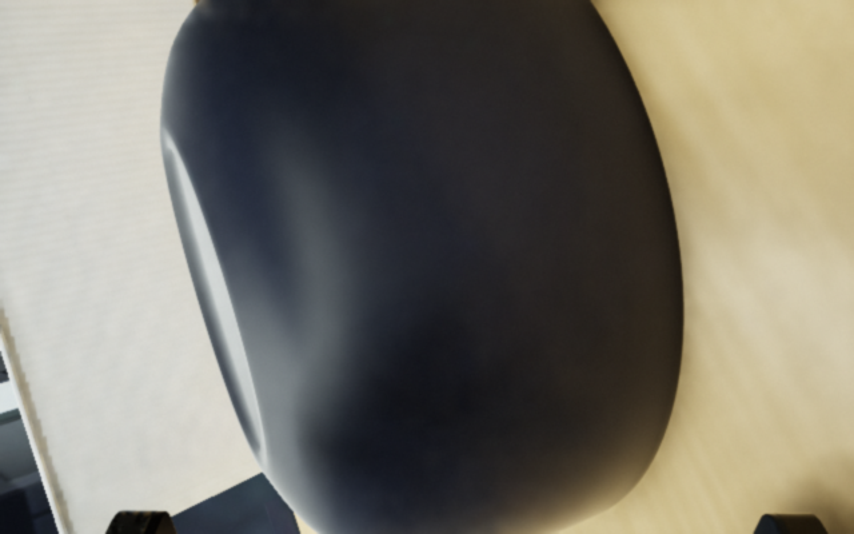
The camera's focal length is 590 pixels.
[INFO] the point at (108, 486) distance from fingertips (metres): 0.33
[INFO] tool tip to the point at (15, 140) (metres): 0.36
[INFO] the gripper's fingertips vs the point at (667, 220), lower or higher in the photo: lower
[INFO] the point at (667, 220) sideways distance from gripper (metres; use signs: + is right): 0.03
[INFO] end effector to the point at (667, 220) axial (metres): 0.02
